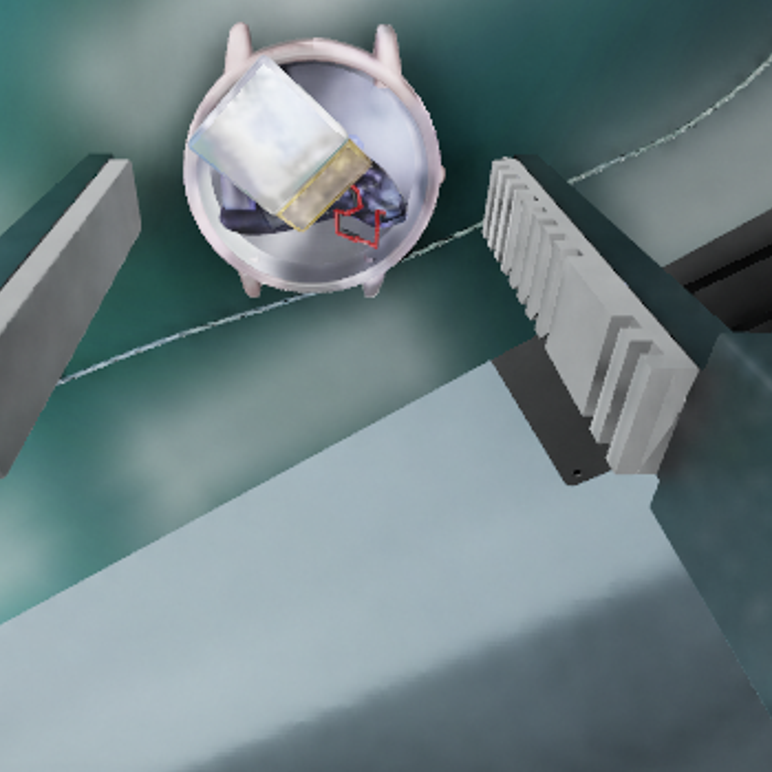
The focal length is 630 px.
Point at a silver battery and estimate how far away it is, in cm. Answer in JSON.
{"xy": [270, 137], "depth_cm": 9.9}
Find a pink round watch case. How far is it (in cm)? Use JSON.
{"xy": [387, 113], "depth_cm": 10.5}
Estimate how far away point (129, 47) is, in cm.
10.3
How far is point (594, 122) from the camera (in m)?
0.11
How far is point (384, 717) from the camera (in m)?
1.66
